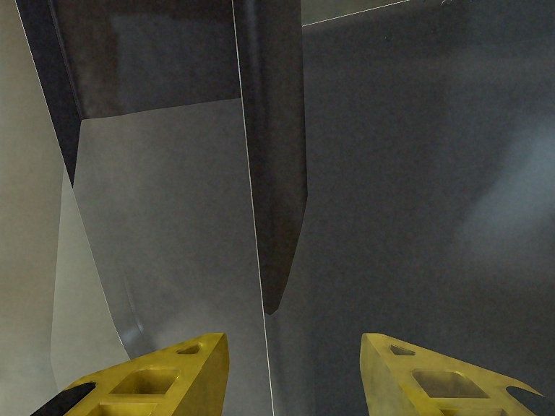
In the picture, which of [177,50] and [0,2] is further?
[0,2]

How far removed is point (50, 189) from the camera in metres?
0.33

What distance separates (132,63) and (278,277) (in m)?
0.14

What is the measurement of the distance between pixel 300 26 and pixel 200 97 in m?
0.07

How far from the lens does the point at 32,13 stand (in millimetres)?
250

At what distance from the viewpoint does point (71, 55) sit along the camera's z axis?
243 millimetres

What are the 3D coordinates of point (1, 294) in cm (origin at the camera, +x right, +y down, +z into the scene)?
(-29.4, 9.2, 32.6)

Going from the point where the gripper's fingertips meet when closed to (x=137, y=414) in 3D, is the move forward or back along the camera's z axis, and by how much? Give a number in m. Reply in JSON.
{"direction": "back", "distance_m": 0.034}

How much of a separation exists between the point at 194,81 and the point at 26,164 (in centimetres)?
30.0

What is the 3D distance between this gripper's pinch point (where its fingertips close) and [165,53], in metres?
0.13

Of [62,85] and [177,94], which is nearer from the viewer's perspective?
[177,94]

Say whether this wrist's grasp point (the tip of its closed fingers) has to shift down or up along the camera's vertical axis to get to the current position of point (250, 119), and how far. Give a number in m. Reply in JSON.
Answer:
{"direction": "up", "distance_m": 0.063}

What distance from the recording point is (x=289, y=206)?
7.9 centimetres

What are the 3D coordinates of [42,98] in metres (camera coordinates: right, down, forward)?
(-0.241, -0.113, 0.315)

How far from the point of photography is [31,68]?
0.30m

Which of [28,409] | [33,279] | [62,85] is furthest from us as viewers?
[33,279]

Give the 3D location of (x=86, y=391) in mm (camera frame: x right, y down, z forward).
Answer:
(-38, 36, 61)

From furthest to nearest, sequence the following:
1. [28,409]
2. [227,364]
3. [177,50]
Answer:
1. [28,409]
2. [177,50]
3. [227,364]

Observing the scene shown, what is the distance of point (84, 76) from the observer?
23.4cm

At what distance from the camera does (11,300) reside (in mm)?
332

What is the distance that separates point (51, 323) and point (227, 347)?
37.5 centimetres

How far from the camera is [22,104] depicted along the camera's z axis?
307 mm

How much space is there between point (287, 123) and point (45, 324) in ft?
1.38

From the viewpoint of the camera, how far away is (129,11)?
14.8cm

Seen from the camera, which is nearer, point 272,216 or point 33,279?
point 272,216

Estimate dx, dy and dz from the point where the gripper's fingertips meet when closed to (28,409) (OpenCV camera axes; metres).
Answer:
(-0.247, 0.154, 0.206)

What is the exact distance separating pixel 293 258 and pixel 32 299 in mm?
390
